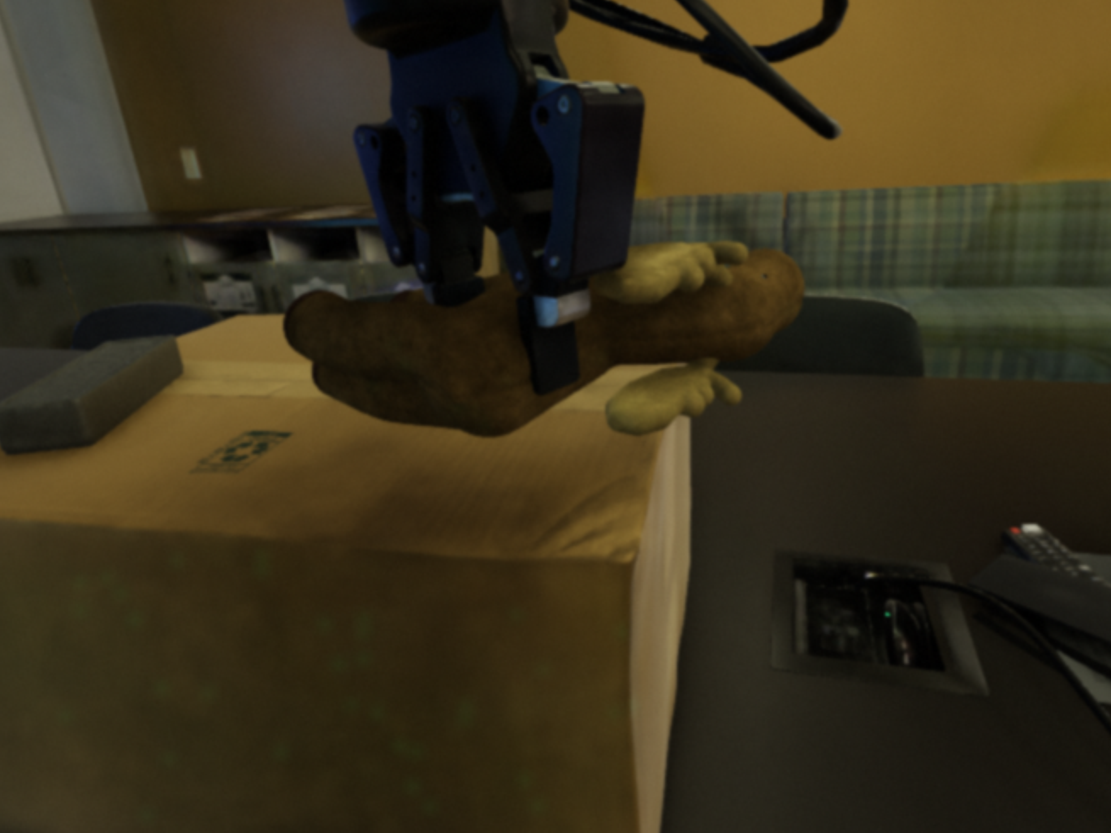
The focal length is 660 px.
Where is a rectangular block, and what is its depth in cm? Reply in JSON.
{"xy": [95, 402], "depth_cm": 39.6}
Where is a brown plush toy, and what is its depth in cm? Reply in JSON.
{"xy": [360, 345], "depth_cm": 24.4}
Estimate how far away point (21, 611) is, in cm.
34.0
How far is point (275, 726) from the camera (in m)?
0.333
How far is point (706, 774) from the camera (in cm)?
45.0
